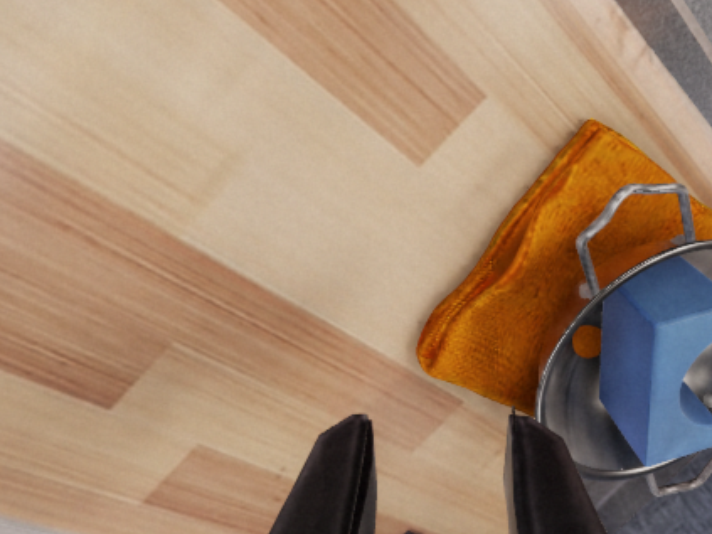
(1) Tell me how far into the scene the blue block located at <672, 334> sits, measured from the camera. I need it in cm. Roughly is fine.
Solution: 14 centimetres
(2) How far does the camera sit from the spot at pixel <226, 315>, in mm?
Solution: 178 millimetres
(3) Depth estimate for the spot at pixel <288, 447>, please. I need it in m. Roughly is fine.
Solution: 0.21 metres
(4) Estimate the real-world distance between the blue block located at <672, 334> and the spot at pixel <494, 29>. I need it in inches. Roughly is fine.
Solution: 4 inches
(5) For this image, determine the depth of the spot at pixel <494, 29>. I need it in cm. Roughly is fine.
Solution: 13 centimetres
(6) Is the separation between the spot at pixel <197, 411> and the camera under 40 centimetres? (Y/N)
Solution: Y
